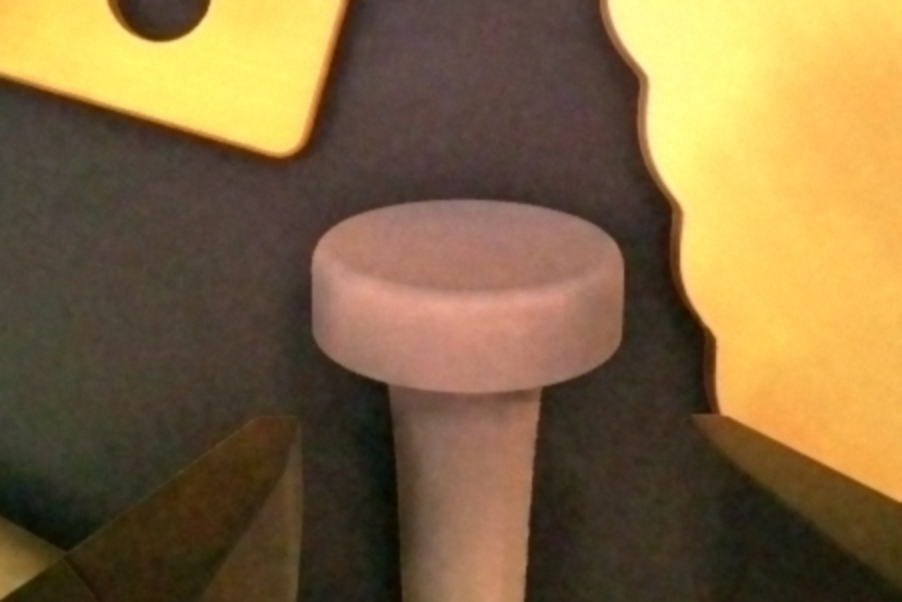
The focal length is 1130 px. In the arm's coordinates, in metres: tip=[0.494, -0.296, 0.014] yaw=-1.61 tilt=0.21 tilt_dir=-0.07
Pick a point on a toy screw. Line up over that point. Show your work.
Toy screw: pixel (471, 413)
Where the gripper would land: (481, 443)
Offset right in the image: about -0.001 m
Offset up in the image: about 0.003 m
Image right, in the arm's axes = (cos(yaw), sin(yaw)) = (cos(-1.61), sin(-1.61)) = (-0.039, -0.999)
Image up, in the arm's axes = (-sin(yaw), cos(yaw)) = (0.999, -0.039)
Move = offset right * image right + offset up * image up = -0.001 * (-0.039, -0.999) + 0.003 * (0.999, -0.039) = (0.003, 0.001) m
Goal = tip + move = (0.494, -0.296) + (0.003, 0.001) = (0.497, -0.295) m
Length of the move = sqrt(0.003^2 + 0.001^2) = 0.003 m
Already lined up (within 0.02 m)? 0.003 < 0.02, so yes
